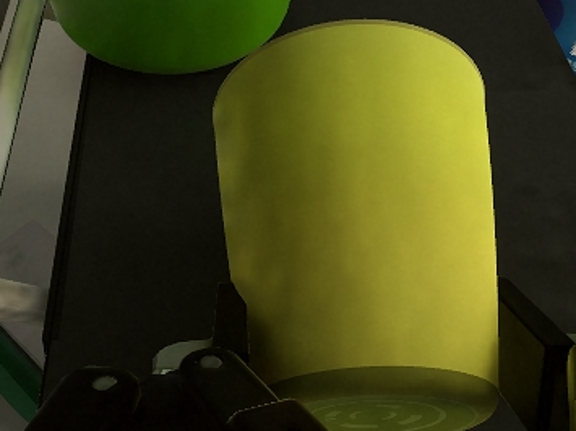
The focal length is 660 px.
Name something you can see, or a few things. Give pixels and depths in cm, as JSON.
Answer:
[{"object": "yellow cup", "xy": [331, 146], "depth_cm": 14.5}]

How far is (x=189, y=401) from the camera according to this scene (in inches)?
4.65

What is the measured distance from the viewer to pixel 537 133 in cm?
26.1

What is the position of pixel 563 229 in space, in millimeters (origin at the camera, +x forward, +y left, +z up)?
(233, -94, -5)

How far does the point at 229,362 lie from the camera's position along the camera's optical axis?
0.118 meters

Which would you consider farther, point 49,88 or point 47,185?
point 49,88

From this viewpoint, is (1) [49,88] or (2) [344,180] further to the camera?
(1) [49,88]

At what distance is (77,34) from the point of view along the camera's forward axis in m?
0.256

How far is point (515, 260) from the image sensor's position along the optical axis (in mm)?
224

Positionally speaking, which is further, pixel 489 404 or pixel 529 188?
pixel 529 188

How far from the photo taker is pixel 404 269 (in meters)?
0.134

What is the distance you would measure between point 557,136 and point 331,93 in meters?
0.144

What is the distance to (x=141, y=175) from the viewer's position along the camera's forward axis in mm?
232

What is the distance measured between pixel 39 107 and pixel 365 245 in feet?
1.527

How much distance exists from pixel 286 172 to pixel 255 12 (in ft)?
0.401

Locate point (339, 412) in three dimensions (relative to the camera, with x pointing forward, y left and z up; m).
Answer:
(0.145, -0.011, -0.043)

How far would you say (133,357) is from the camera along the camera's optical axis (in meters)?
0.191

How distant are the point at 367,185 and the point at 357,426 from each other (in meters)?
0.058
